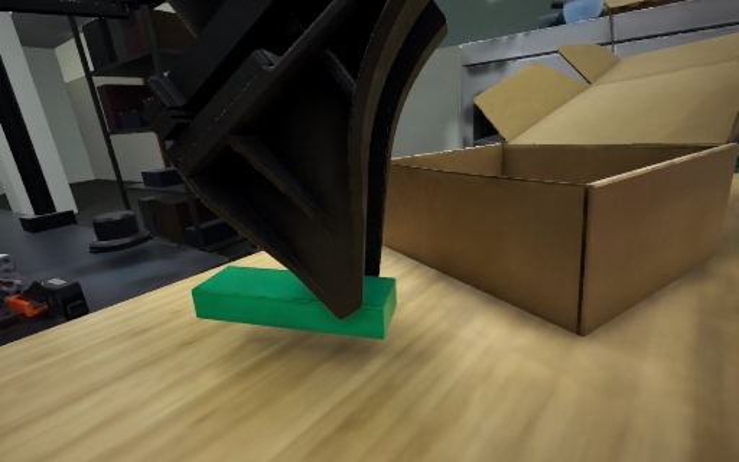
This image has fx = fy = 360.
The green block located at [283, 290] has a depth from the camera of 0.158 m.
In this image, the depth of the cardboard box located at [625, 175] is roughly 0.152 m.
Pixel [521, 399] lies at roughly 0.131 m from the camera.
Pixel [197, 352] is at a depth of 0.179 m.
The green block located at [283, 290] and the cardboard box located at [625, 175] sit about 0.155 m from each other.
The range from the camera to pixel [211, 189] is 0.123 m.
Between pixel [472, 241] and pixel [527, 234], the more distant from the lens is pixel [472, 241].
